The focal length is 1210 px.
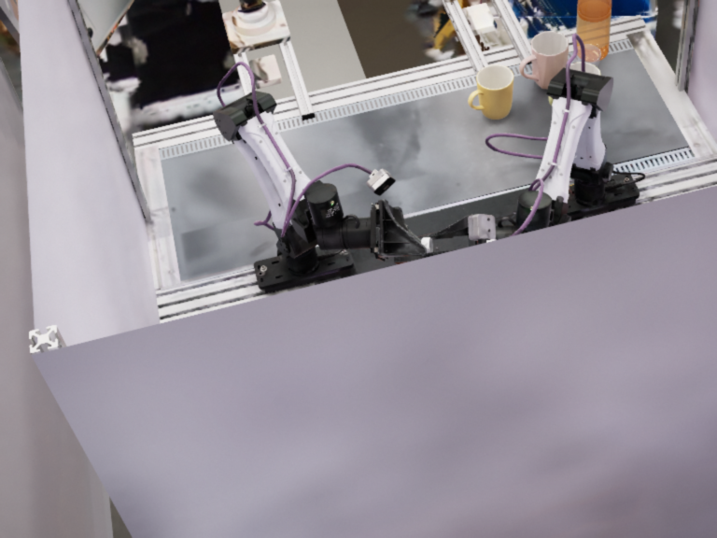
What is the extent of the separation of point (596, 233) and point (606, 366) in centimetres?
27.1

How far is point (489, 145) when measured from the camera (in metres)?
2.578

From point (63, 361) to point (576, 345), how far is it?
616 mm

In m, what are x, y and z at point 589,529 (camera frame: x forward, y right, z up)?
(1.889, 0.360, -0.405)

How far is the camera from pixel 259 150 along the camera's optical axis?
225.4 cm

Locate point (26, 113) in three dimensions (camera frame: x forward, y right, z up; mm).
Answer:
(1538, -421, 197)

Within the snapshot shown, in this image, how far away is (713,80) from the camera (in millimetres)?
2562

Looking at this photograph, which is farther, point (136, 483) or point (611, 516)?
point (611, 516)

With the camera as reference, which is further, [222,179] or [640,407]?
[222,179]

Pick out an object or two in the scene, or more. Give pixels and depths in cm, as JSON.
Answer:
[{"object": "yellow mug", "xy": [487, 91], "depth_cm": 265.1}, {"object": "pink mug", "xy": [550, 60], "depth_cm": 268.8}]

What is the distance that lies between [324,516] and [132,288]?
2.208ft

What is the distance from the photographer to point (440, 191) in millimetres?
2612

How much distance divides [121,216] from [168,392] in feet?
3.062

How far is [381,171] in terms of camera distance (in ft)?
7.094

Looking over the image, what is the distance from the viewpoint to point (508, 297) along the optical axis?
4.556 feet

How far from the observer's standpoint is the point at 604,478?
1.775 m

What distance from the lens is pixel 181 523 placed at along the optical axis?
63.07 inches

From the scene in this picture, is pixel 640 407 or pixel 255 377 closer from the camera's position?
pixel 255 377
